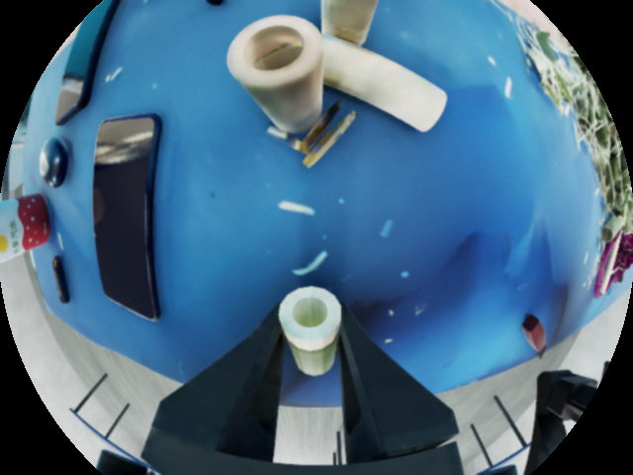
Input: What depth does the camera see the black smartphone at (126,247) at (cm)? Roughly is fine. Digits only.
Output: 12
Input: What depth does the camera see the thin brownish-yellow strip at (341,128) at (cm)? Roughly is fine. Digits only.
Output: 10
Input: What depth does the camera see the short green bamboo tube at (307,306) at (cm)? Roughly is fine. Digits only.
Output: 10
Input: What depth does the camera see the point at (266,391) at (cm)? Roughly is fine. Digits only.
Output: 8
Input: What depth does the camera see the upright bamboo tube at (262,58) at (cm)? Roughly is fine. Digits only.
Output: 6
